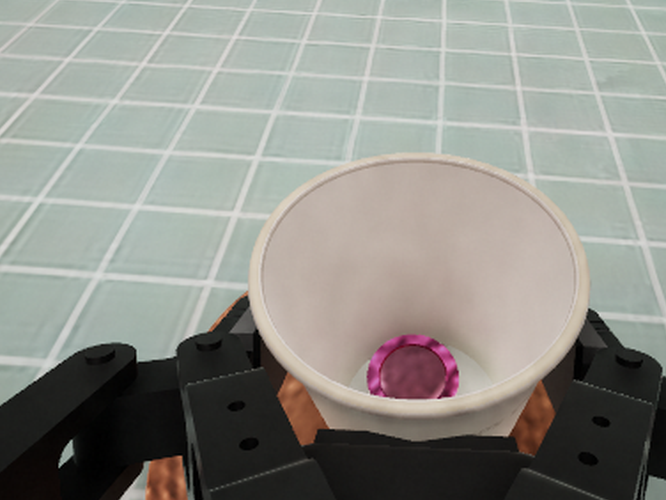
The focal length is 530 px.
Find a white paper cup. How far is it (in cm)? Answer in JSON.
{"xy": [342, 273], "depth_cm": 15.4}
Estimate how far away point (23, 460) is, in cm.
7.3
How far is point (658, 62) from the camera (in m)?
0.352
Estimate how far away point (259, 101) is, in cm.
31.2
